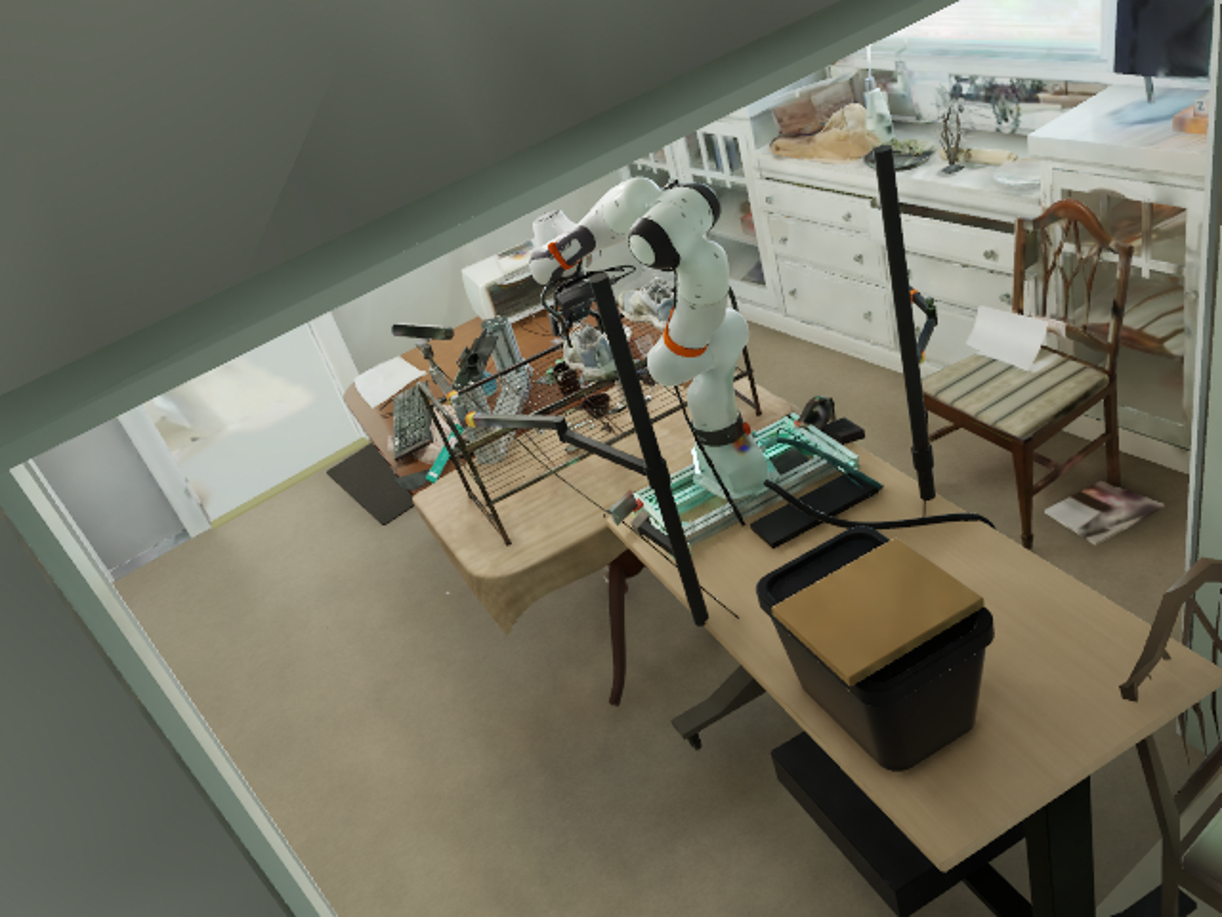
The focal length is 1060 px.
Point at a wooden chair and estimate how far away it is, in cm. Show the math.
Location: (1041, 392)
Edges: (945, 368), (1116, 378)
Apparent span = √((1116 - 945)² + (378 - 368)²) = 171 px
Real span ≈ 50.9 cm
Distance from the camera = focal length · real span / apparent span = 1060 · 50.9 / 171 = 315.5 cm
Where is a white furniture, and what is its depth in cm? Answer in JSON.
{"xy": [818, 239], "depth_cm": 438.4}
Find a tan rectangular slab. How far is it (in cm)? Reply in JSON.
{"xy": [863, 606], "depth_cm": 176.3}
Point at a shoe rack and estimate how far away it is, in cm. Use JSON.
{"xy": [497, 520], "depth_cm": 273.1}
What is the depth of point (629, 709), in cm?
323.5
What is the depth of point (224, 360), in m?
0.781
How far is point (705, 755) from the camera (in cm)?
301.7
